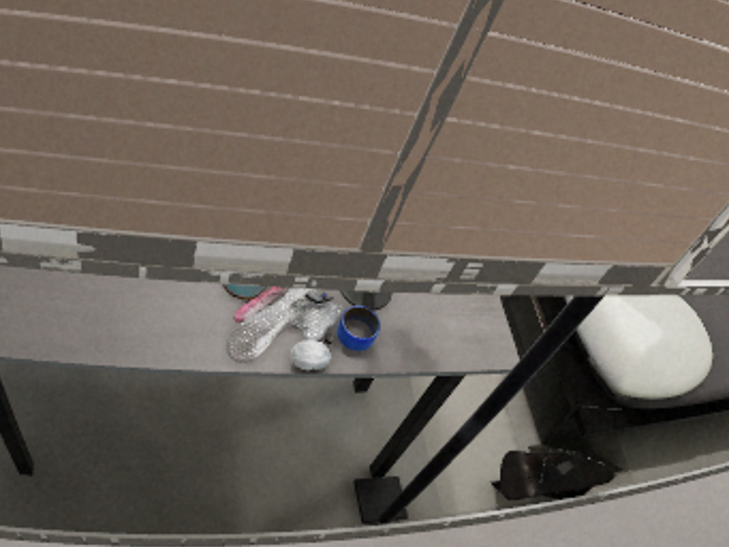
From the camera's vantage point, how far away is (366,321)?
4.522 ft

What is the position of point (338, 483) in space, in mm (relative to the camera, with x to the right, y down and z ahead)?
(-86, 623, 1923)

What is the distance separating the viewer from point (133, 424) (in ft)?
6.067

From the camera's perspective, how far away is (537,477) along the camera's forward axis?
1944 mm

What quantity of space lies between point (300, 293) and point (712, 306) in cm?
177.7

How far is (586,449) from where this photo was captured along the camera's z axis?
222.2cm

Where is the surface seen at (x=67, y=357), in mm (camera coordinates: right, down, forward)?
(-541, 163, 1138)

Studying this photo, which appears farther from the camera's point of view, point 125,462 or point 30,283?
point 125,462

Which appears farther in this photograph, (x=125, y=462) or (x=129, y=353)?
(x=125, y=462)

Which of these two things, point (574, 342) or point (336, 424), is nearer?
point (336, 424)

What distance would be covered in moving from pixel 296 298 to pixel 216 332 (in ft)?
0.598

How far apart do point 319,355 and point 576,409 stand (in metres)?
1.099

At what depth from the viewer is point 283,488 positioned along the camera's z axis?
1.868 meters

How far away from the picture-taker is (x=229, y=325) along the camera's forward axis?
1.288 m

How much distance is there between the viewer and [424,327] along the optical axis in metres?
1.420

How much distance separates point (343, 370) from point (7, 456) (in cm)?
108.0

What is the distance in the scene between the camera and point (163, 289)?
1.291 m

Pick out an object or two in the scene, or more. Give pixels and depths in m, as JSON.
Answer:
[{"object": "bubble wrap", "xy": [255, 338], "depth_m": 1.273}, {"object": "black bag", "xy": [559, 481], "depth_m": 1.950}]
